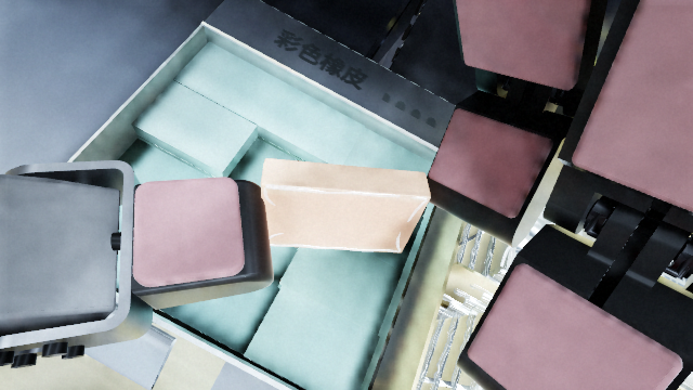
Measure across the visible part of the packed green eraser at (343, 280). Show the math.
Real size ≈ 4.1 cm
Opposite edges: (294, 256), (390, 303)
Apparent size = √((390 - 294)² + (303 - 256)²) = 107 px
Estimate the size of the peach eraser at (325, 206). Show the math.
Real size ≈ 4.0 cm
Opposite edges: (264, 201), (420, 215)
Apparent size = √((420 - 264)² + (215 - 201)²) = 157 px
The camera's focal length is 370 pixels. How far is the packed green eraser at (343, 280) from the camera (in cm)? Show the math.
Depth = focal length · real size / apparent size = 370 · 4.1 / 107 = 14.2 cm
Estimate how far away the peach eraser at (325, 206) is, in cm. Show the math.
Depth = focal length · real size / apparent size = 370 · 4.0 / 157 = 9.4 cm
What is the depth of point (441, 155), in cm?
9.2
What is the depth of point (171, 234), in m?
0.073
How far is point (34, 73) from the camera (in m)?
0.167
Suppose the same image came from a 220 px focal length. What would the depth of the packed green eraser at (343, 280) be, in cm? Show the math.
Depth = focal length · real size / apparent size = 220 · 4.1 / 107 = 8.4 cm
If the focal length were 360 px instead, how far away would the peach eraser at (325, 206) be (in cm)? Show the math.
Depth = focal length · real size / apparent size = 360 · 4.0 / 157 = 9.2 cm
